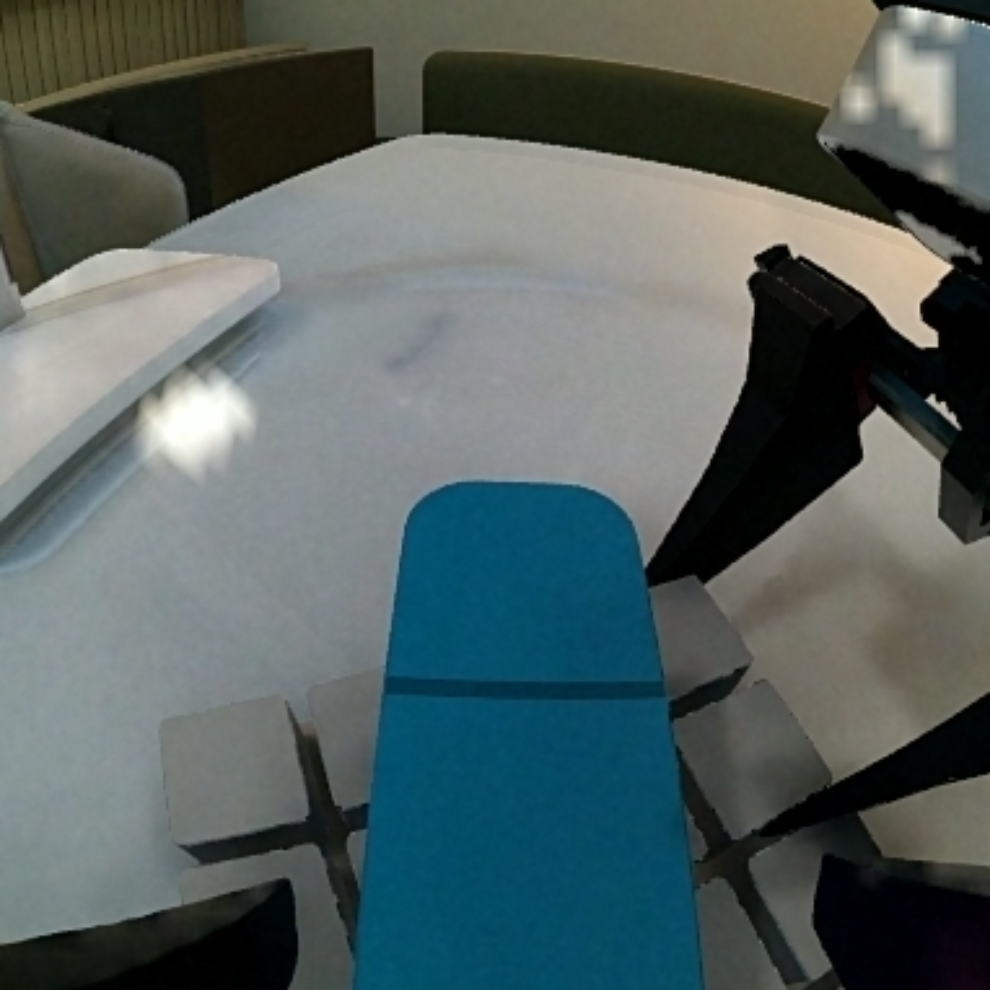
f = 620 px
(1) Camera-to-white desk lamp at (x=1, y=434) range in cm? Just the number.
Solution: 18.7
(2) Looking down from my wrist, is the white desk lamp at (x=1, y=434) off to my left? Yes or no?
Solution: Yes.
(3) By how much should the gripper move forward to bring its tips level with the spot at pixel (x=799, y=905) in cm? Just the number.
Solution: 3.4
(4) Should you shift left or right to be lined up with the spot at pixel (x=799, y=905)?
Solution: right
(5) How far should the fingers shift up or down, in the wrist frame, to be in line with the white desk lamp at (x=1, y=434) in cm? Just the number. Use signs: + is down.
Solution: -9.0
